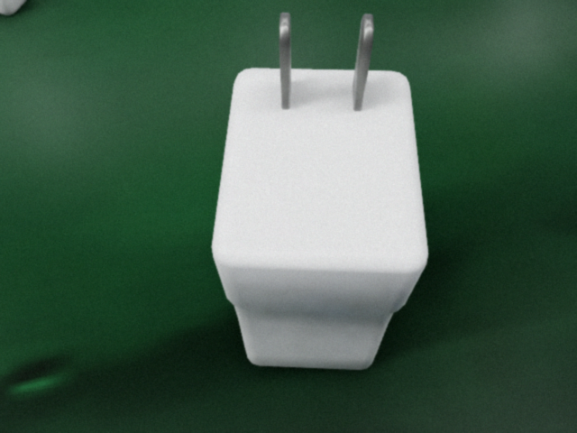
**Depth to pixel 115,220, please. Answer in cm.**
Maybe 15.0 cm.

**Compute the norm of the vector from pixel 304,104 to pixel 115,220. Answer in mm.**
My estimate is 86 mm.

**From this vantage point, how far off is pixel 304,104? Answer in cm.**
The depth is 8.8 cm.

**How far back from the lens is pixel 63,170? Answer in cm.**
It's roughly 16.0 cm from the lens.

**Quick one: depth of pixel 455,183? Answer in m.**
Its depth is about 0.155 m.

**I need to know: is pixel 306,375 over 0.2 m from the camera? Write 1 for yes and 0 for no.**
0

